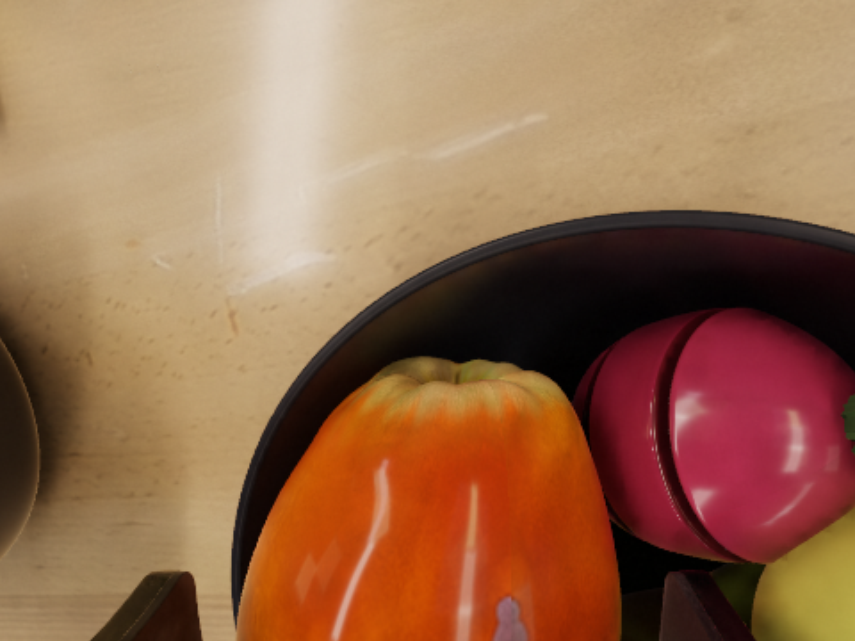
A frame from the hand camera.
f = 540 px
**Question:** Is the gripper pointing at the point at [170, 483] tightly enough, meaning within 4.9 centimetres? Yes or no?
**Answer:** no

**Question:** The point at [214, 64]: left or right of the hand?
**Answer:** left

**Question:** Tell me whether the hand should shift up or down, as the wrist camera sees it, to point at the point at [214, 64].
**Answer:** up

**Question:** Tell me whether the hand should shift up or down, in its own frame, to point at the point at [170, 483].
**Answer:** down

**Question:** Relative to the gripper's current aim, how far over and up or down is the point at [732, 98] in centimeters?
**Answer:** 7.2 right / 10.0 up

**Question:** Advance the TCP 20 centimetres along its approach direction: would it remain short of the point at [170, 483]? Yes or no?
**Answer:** no

